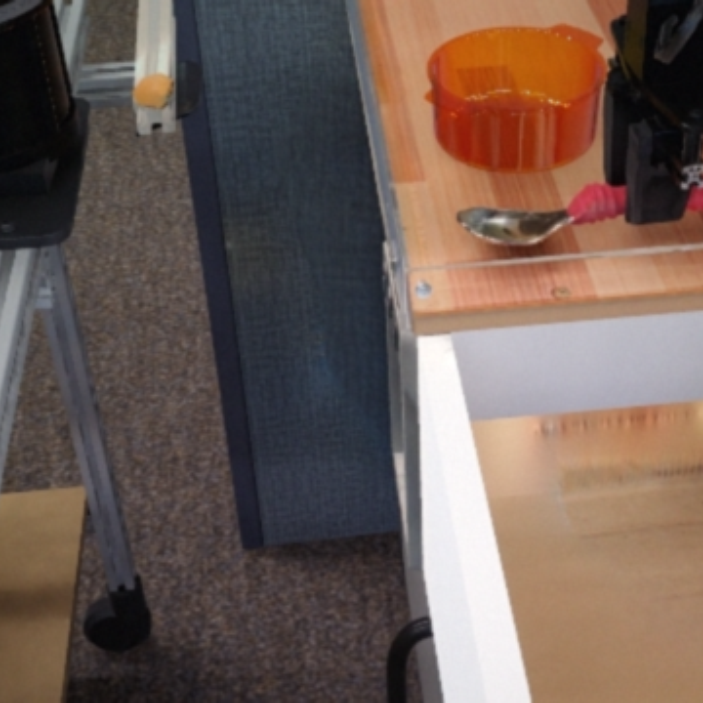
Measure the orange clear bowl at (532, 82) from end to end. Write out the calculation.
True span ~ 8.1 cm
Edge pixels: (431, 105), (601, 95)
Apparent span = sqrt((601 - 431)**2 + (105 - 95)**2) = 170 px
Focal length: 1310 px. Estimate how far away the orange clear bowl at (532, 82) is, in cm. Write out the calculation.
Depth = focal length * true span / apparent span = 1310 * 8.1 / 170 = 62.4 cm
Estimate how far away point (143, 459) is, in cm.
125.1
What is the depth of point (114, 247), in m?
1.541
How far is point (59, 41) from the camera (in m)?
0.625
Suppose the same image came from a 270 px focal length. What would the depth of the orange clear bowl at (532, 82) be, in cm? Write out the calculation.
Depth = focal length * true span / apparent span = 270 * 8.1 / 170 = 12.9 cm
